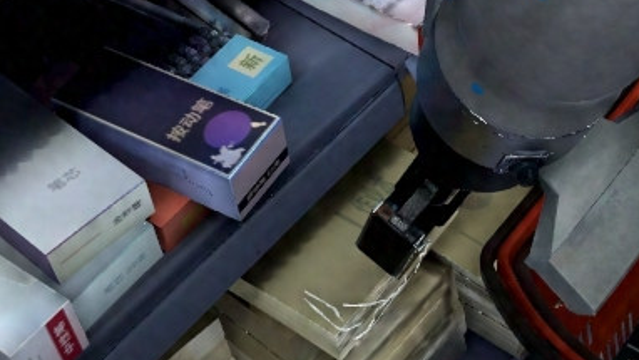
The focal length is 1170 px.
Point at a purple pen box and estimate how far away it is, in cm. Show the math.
Location: (122, 102)
Opposite edges: (67, 82), (277, 177)
Apparent span = sqrt((277 - 67)^2 + (177 - 82)^2) = 230 px
Real span ≈ 13.8 cm
Distance from the camera = focal length * real span / apparent span = 1170 * 13.8 / 230 = 70.2 cm
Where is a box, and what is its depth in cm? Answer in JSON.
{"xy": [12, 159], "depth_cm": 66.6}
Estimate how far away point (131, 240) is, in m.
0.661
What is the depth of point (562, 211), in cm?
53.8
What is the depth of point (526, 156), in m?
0.522
